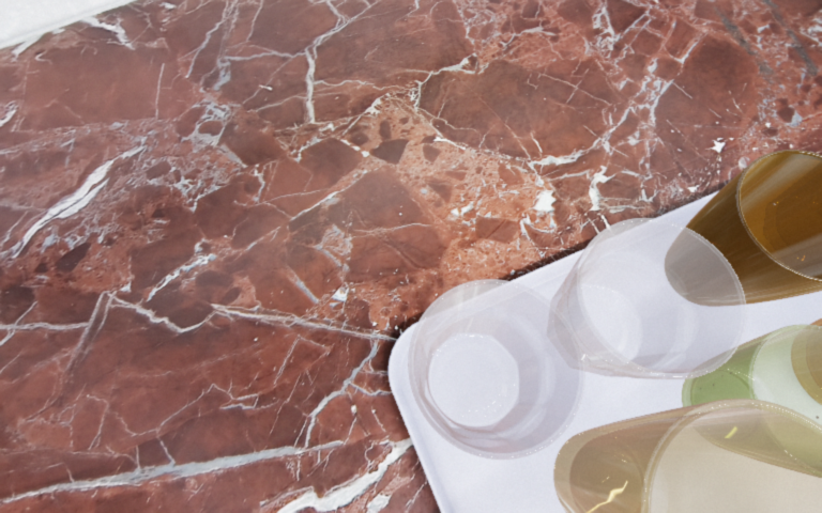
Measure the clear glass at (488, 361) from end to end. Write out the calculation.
Actual span ≈ 8.3 cm
Opposite edges: (431, 304), (561, 434)
Apparent span = √((561 − 431)² + (434 − 304)²) = 184 px
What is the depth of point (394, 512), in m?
0.27
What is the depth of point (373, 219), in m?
0.34
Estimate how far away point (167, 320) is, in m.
0.31
